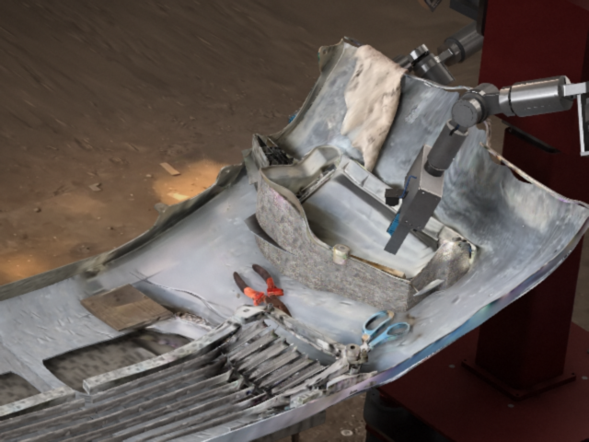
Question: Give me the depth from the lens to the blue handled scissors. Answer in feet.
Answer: 13ft.

